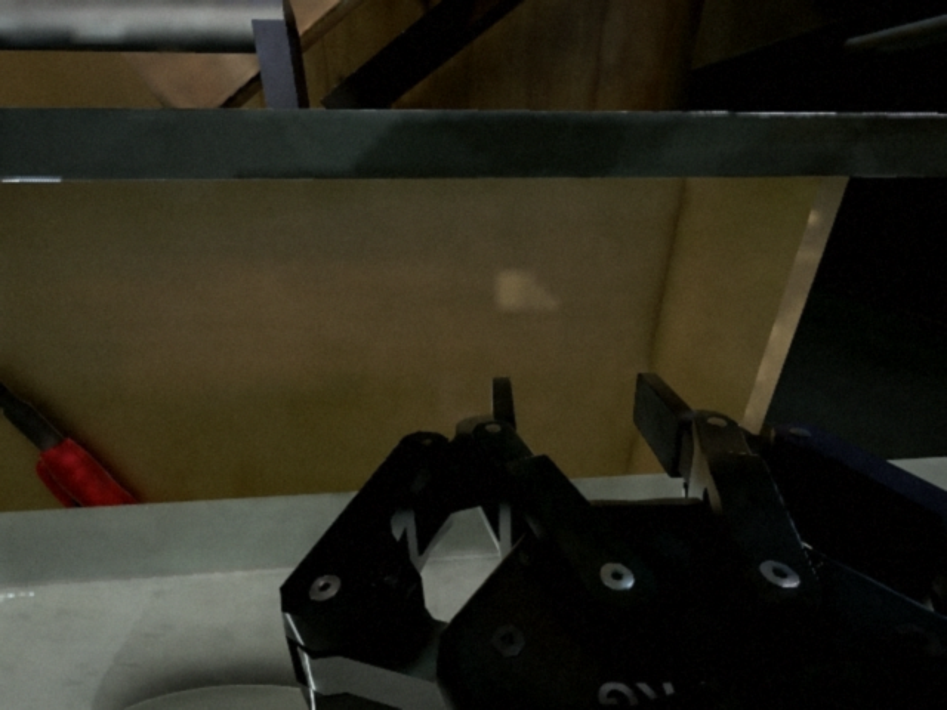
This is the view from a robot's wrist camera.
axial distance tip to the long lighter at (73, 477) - 90 mm.
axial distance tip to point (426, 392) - 133 mm.
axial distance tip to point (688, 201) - 131 mm.
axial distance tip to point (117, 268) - 104 mm.
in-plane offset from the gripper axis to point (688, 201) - 93 mm right / 71 mm up.
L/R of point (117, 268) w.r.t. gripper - Left.
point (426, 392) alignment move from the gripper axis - 76 mm left / 62 mm down.
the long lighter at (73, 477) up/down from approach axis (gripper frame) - 109 mm down.
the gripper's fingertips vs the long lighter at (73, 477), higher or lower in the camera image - Higher.
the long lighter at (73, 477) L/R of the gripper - Left.
